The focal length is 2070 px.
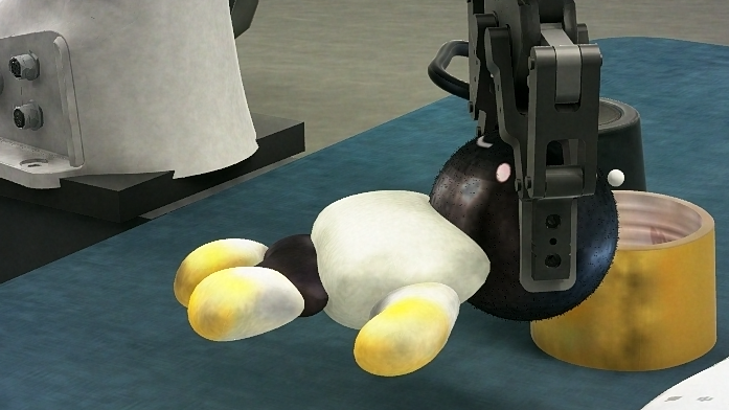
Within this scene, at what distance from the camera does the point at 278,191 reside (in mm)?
1211

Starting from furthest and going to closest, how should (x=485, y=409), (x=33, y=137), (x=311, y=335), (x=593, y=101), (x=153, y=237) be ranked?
(x=33, y=137)
(x=153, y=237)
(x=311, y=335)
(x=485, y=409)
(x=593, y=101)

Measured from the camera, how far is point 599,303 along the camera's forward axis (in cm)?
93.6

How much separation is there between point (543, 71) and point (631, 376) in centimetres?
22.5

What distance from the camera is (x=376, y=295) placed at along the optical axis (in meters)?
0.81

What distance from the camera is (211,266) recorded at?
2.752 ft

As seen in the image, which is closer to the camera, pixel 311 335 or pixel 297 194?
pixel 311 335

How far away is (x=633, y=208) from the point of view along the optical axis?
39.57 inches

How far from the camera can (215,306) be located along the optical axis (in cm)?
80.5

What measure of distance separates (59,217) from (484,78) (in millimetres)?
440

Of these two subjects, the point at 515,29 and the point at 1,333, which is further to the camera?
the point at 1,333

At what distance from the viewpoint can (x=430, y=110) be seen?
1376 mm

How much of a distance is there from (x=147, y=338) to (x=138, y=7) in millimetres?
258

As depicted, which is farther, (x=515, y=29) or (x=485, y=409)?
(x=485, y=409)

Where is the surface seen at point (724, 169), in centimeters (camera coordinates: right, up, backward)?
(21.5, 2.1, -123.6)

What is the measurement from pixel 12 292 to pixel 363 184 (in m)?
0.25

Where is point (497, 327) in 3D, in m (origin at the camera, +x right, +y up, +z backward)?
(0.064, -0.059, -0.997)

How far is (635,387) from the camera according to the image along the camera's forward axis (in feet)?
3.03

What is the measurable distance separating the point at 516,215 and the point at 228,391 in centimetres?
18.6

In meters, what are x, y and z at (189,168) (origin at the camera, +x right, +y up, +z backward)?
(-0.101, 0.021, -1.202)

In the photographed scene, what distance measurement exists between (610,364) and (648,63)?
1.898 ft

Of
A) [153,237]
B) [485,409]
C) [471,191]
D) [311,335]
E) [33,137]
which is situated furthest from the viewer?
[33,137]

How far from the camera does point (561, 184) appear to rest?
778mm
